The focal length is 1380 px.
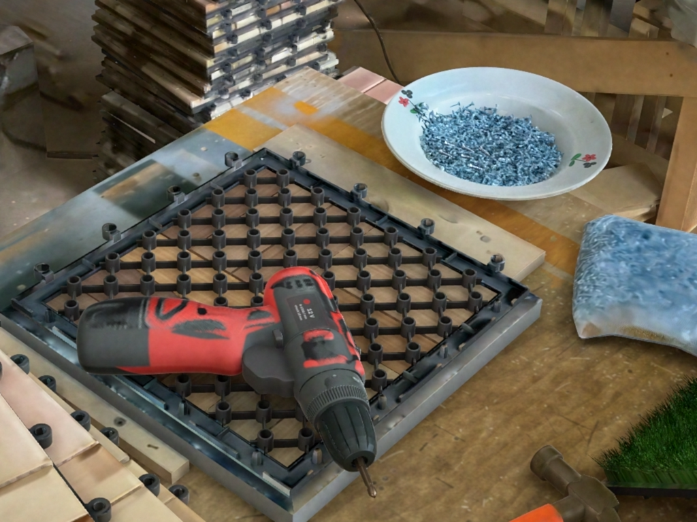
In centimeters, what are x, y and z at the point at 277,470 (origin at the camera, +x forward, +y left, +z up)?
(96.2, 5.0, -14.7)

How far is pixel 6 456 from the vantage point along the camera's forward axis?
2.742 ft

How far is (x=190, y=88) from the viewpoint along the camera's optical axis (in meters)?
2.21

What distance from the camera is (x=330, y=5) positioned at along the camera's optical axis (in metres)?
2.29

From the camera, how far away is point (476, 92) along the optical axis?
1.36m

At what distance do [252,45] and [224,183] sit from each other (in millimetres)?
1032

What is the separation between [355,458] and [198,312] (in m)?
0.16

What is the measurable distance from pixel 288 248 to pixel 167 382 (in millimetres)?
179

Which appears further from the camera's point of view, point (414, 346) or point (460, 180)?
point (460, 180)

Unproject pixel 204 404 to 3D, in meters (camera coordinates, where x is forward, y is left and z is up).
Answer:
(1.013, 0.106, -0.105)

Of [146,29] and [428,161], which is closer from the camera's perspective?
[428,161]

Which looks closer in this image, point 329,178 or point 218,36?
point 329,178

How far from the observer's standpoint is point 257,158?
4.123 ft

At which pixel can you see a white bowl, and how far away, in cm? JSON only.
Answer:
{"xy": [561, 107], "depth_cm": 133.9}

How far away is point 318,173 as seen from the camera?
1268mm

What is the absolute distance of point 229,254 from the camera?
1.15 metres

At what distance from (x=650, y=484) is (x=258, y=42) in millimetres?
1408

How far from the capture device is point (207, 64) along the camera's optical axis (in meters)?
2.16
